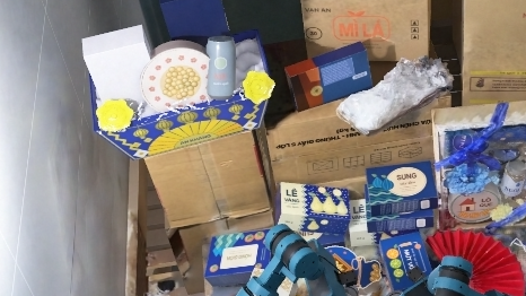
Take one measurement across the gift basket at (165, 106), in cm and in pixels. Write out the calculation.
True size ≈ 36.2 cm
Edge pixels: (90, 90), (261, 45)
Apparent size = √((261 − 90)² + (90 − 45)²) = 177 px
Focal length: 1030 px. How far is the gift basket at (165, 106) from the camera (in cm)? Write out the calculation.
Depth = focal length × true size / apparent size = 1030 × 36.2 / 177 = 210.7 cm
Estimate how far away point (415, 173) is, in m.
2.374
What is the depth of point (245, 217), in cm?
240.0
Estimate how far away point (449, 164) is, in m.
2.299
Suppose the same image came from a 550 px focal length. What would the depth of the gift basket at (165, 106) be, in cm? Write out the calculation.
Depth = focal length × true size / apparent size = 550 × 36.2 / 177 = 112.5 cm
